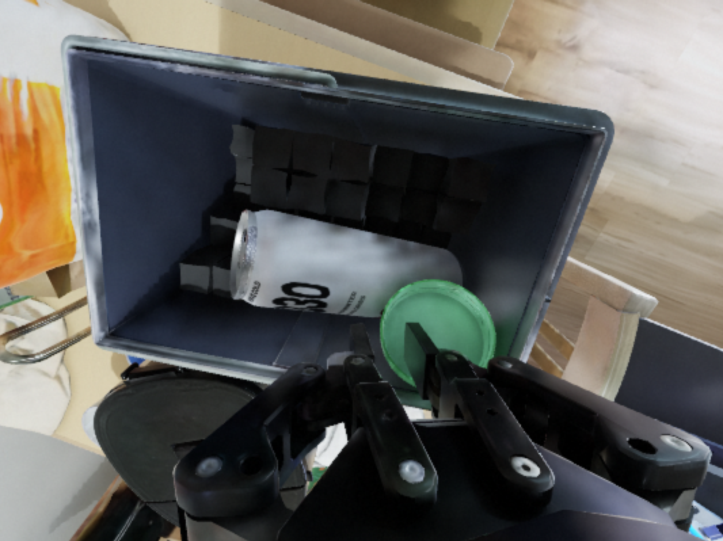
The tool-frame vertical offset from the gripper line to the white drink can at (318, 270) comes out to 1.4in up.
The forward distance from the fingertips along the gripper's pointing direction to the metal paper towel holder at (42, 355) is 3.9in.
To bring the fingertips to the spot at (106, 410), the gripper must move 7.4in to the left, 3.0in down and 2.5in forward.
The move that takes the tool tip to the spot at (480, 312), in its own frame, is 2.2in to the right, 0.5in up and 0.3in forward.
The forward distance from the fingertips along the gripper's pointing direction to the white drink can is 0.5in.
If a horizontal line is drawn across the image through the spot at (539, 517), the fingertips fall above it.
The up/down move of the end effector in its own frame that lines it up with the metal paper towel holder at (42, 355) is 2.0in down.
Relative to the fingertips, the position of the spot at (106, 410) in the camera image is lower.
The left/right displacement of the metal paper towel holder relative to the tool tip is 10.0in to the left.
